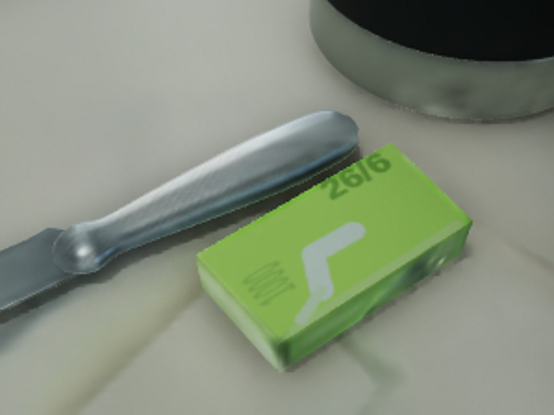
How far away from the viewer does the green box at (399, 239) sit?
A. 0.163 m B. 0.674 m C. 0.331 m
A.
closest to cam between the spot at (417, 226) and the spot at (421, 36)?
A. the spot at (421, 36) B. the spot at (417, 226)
B.
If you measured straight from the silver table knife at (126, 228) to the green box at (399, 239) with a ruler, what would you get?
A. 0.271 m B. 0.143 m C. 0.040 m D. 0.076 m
D.
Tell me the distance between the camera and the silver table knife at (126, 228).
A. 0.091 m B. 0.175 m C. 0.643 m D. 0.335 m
B.
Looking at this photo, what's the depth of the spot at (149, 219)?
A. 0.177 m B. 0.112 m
A.
